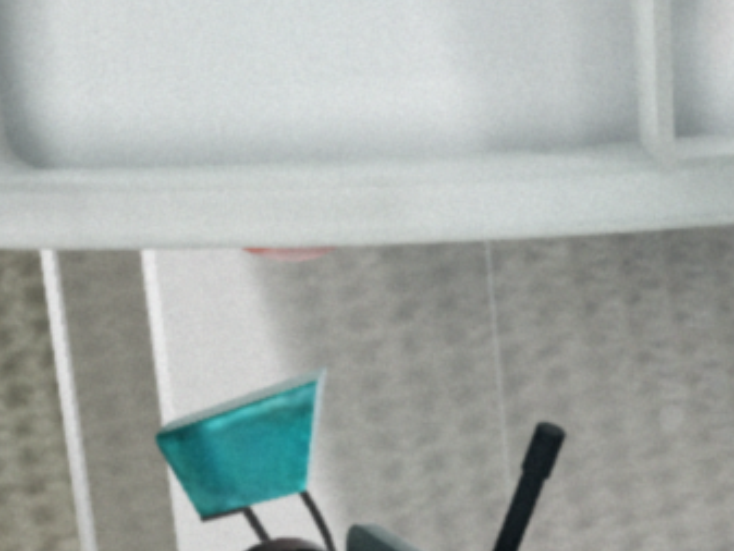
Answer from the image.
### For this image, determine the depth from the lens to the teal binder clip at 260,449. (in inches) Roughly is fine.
10 in

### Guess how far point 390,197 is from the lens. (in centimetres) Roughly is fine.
18 cm

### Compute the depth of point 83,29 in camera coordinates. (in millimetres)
201 mm

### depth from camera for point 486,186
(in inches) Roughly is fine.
7 in

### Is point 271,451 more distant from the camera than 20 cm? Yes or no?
yes

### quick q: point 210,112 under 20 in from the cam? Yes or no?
yes

